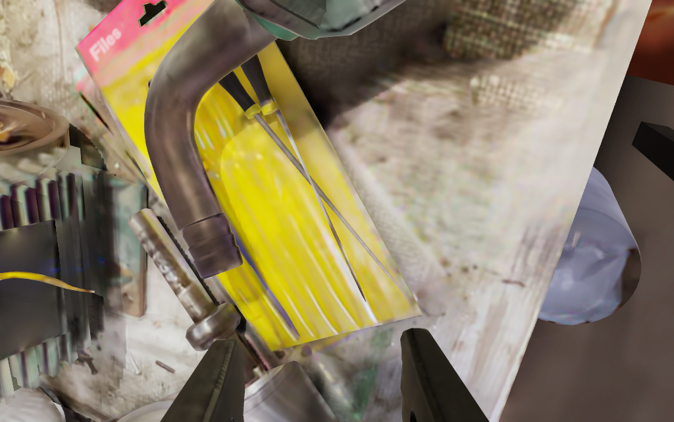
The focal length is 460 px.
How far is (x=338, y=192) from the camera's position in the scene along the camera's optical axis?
22.8 centimetres

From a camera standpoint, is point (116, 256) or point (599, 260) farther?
point (599, 260)

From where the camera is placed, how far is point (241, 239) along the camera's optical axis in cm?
25.5

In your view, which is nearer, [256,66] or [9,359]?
[256,66]

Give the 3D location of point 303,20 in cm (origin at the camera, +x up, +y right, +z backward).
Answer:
(6.3, -1.1, -15.4)

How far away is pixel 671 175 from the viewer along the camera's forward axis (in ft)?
2.06

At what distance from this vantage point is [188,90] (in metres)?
0.19

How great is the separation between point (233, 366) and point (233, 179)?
0.17 meters

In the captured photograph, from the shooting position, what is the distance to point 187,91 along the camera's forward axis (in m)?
0.19

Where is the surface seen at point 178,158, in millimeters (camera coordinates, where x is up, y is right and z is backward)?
(22, -67, -195)

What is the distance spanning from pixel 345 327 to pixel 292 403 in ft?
0.17

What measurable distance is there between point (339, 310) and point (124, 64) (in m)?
0.17

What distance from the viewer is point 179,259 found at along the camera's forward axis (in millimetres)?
264

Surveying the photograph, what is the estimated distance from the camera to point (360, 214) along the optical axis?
229 millimetres

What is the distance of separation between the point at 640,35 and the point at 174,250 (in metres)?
0.44

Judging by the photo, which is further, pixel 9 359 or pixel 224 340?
pixel 9 359

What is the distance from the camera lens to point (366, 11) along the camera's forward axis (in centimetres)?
15.8

